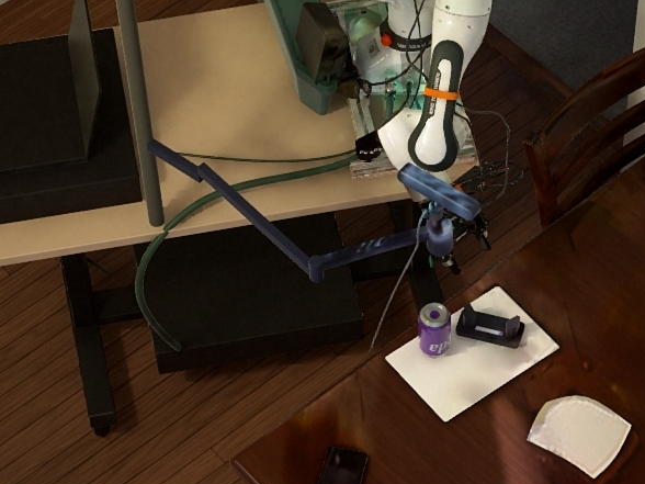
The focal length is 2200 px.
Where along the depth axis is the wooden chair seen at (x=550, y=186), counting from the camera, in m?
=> 4.69
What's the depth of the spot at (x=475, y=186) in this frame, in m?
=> 4.40
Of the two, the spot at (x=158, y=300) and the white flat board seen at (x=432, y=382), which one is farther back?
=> spot at (x=158, y=300)
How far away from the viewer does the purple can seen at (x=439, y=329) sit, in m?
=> 4.42
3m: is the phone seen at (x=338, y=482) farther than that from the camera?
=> Yes
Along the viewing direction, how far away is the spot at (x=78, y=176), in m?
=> 4.69
